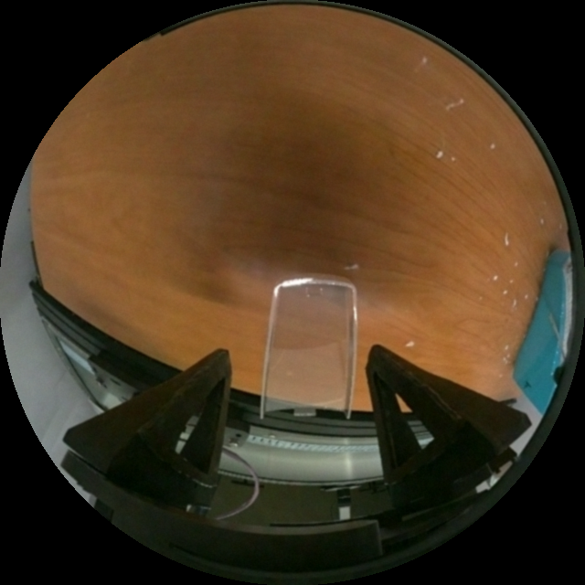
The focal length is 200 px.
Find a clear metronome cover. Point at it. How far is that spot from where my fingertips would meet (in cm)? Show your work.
Where the fingertips would meet: at (299, 363), depth ≈ 9.6 cm
Clear metronome cover: at (326, 349), depth ≈ 12.9 cm
Ahead = object depth - fingertip depth = 12.9 - 9.6 = 3.3 cm
Right of the fingertips ≈ 1.9 cm
Down from the fingertips ≈ 0.3 cm
Total distance = sqrt(ahead^2 + right^2 + down^2) = sqrt(3.3^2 + 1.9^2 + 0.3^2) = 3.8 cm
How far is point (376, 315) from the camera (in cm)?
11.9
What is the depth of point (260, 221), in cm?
9.4
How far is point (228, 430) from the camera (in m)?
0.159
